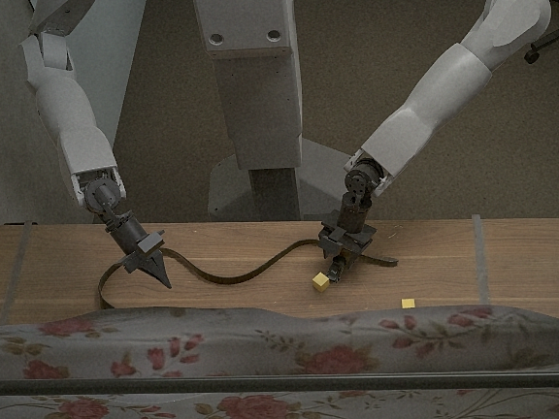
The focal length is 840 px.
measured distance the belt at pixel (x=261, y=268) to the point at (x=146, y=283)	0.9 ft
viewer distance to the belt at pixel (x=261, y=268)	6.0 ft
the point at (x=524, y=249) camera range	6.0 ft
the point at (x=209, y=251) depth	6.2 ft
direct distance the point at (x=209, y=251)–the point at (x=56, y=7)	2.0 ft
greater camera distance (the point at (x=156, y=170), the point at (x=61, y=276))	the point at (x=156, y=170)
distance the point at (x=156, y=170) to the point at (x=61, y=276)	4.4 ft
